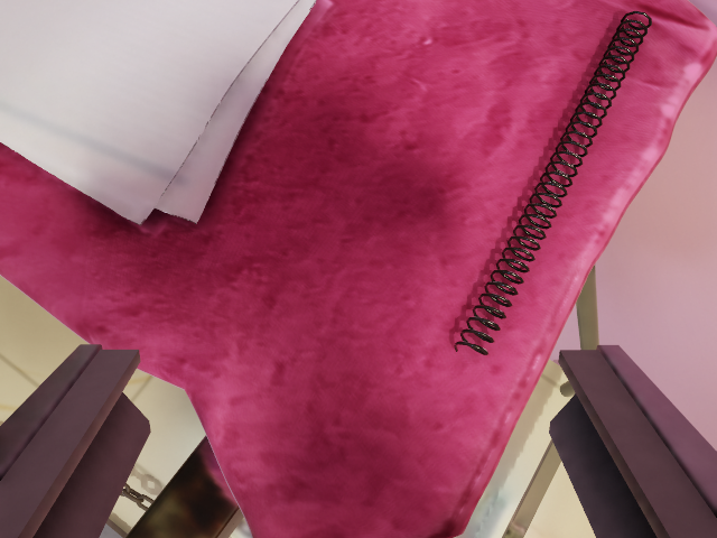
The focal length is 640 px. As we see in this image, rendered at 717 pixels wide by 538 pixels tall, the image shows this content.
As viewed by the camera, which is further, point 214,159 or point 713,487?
point 214,159

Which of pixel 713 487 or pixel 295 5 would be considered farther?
pixel 295 5

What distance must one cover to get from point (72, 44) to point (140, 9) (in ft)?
0.125

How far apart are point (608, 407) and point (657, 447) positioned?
0.011m

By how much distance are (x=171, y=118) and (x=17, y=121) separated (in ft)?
0.242

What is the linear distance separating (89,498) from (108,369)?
0.075 feet

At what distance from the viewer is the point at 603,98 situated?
12.47 inches

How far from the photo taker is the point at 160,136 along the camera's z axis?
30.3cm

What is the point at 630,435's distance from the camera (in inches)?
3.92

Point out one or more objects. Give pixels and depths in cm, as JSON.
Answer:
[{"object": "black spiral coil", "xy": [485, 337], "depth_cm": 26.6}]

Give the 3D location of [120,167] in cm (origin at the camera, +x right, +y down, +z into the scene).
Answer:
(-11.1, -4.7, 29.8)

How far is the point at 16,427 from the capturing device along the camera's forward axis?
100 mm

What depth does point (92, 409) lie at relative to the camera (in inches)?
4.17

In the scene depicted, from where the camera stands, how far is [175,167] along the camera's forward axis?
0.298 m

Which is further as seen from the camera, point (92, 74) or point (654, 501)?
point (92, 74)

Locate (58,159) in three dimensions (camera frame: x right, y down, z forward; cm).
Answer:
(-14.0, -5.1, 30.0)

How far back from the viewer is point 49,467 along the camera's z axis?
0.303 ft

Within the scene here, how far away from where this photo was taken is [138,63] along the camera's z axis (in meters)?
0.316
